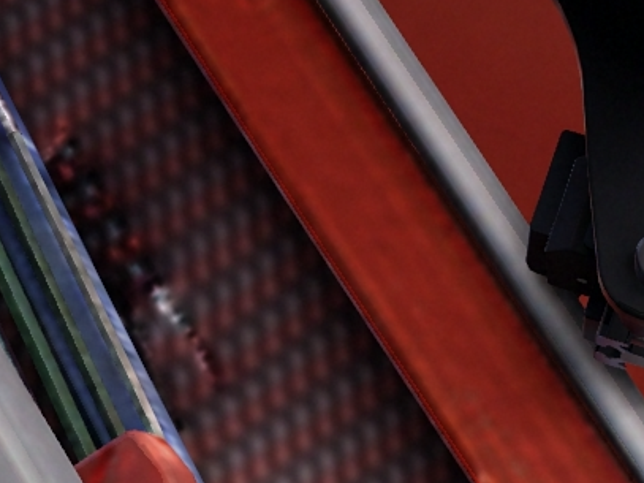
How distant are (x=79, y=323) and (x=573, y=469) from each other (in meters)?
0.07

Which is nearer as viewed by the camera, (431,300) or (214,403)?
(431,300)

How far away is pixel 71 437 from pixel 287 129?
0.04 m

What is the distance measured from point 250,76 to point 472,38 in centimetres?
35.2

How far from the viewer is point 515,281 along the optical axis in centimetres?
32.4

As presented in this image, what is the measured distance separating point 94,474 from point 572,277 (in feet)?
0.20

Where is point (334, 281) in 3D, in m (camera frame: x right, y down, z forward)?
(0.002, 0.005, 0.360)

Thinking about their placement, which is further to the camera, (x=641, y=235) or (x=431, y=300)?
(x=431, y=300)

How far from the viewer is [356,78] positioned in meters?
0.34

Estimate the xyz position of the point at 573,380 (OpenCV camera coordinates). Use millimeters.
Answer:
(27, 15, 322)

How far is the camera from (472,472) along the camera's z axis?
32.0 centimetres

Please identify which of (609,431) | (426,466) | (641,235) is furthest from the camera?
(426,466)

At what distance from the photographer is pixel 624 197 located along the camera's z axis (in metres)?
0.29

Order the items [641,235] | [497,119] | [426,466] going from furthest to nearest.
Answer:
[497,119], [426,466], [641,235]

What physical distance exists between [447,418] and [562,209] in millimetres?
29

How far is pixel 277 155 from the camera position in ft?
1.09

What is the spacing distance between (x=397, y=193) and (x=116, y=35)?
0.06 meters

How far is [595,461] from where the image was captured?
0.32 metres

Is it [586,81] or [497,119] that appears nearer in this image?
[586,81]

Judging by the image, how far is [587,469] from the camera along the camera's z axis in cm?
32.0

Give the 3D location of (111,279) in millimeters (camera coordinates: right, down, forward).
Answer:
(-26, 5, 365)

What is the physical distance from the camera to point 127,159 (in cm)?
36.9

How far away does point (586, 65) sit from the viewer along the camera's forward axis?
0.971 feet
